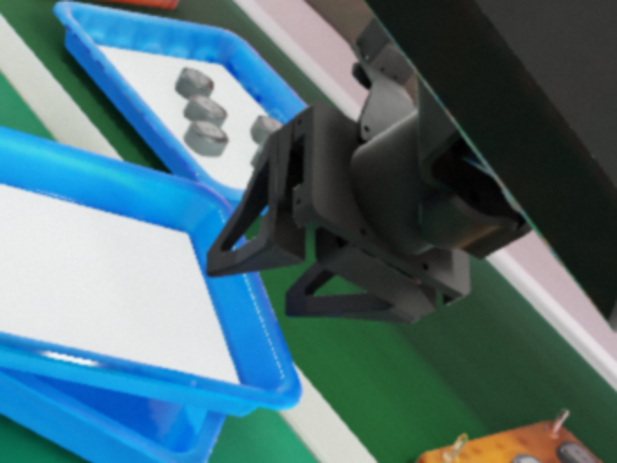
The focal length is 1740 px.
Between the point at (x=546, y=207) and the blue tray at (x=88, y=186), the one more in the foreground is the point at (x=546, y=207).
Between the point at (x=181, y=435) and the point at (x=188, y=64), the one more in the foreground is the point at (x=181, y=435).
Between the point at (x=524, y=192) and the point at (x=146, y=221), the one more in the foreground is the point at (x=524, y=192).
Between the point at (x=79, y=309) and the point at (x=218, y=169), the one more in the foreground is the point at (x=79, y=309).
